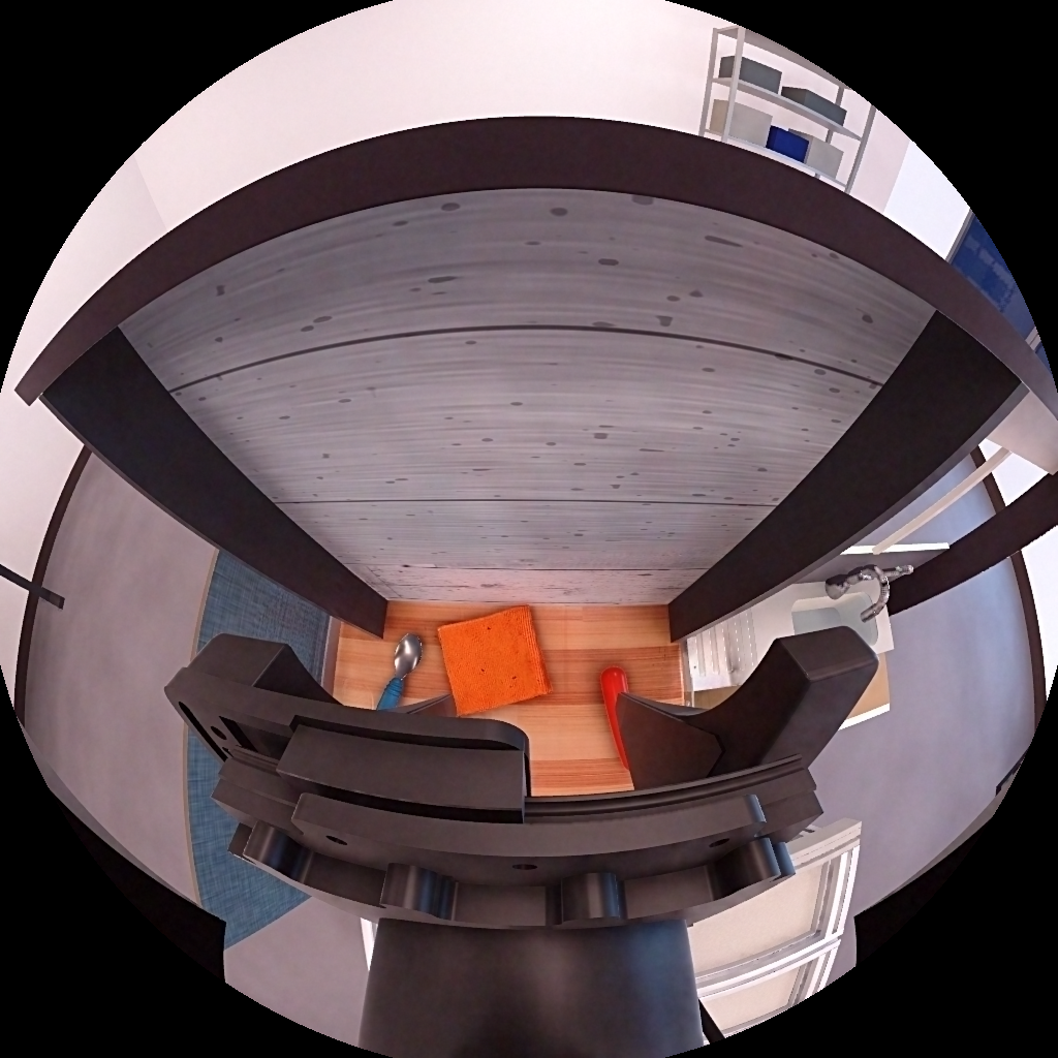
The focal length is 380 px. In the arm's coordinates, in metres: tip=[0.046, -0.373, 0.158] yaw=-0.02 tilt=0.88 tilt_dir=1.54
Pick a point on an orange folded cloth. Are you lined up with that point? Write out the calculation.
Orange folded cloth: pixel (502, 650)
Where the gripper would land, going straight down: (536, 701)
Gap right in the image ≈ -0.034 m
Gap up in the image ≈ 0.053 m
Image right, in the arm's axes = (cos(yaw), sin(yaw)) = (cos(-0.02), sin(-0.02)) = (1.000, -0.020)
Image up, in the arm's axes = (-sin(yaw), cos(yaw)) = (0.020, 1.000)
Move = gap right × image right + gap up × image up = -0.034 × (1.000, -0.020) + 0.053 × (0.020, 1.000) = (-0.033, 0.054) m
Target = tip + move = (0.046, -0.373) + (-0.033, 0.054) = (0.013, -0.319) m
Distance to move = √((-0.033)² + 0.054²) = 0.063 m
Lined up (within 0.02 m)? 0.063 ≥ 0.02, so no
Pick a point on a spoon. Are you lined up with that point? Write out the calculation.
Spoon: pixel (407, 654)
Where the gripper would land, going straight down: (536, 701)
Gap right in the image ≈ -0.139 m
Gap up in the image ≈ 0.046 m
Image right, in the arm's axes = (cos(yaw), sin(yaw)) = (cos(-0.02), sin(-0.02)) = (1.000, -0.020)
Image up, in the arm's axes = (-sin(yaw), cos(yaw)) = (0.020, 1.000)
Move = gap right × image right + gap up × image up = -0.139 × (1.000, -0.020) + 0.046 × (0.020, 1.000) = (-0.138, 0.049) m
Target = tip + move = (0.046, -0.373) + (-0.138, 0.049) = (-0.092, -0.324) m
Distance to move = √((-0.138)² + 0.049²) = 0.146 m
Lined up (within 0.02 m)? 0.146 ≥ 0.02, so no
